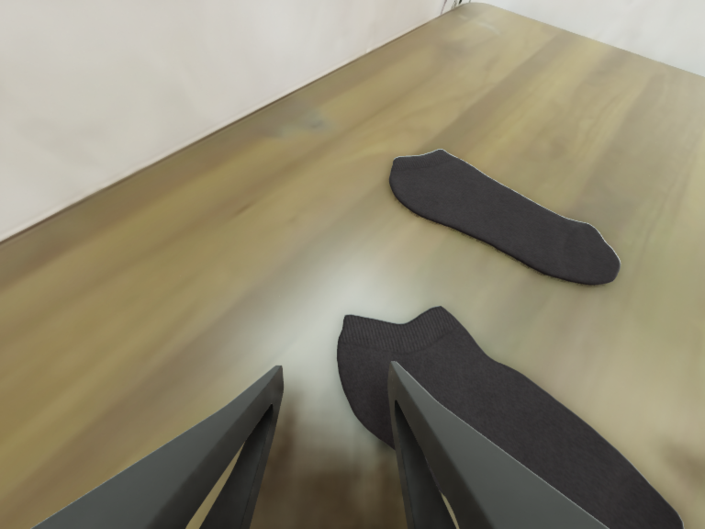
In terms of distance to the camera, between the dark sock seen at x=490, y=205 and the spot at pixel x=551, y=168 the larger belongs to the spot at pixel x=551, y=168.
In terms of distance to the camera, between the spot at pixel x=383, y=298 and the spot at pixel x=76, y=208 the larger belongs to the spot at pixel x=76, y=208.
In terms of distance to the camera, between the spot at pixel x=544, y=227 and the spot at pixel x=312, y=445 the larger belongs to the spot at pixel x=544, y=227.
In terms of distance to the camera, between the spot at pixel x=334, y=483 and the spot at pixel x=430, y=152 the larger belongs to the spot at pixel x=430, y=152.
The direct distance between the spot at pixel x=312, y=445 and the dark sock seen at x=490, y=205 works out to two hundred twenty-four millimetres.
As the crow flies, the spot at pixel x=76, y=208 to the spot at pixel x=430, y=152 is three hundred twenty-three millimetres.
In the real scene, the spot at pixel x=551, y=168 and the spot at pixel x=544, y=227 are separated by eighty-six millimetres, point to point.
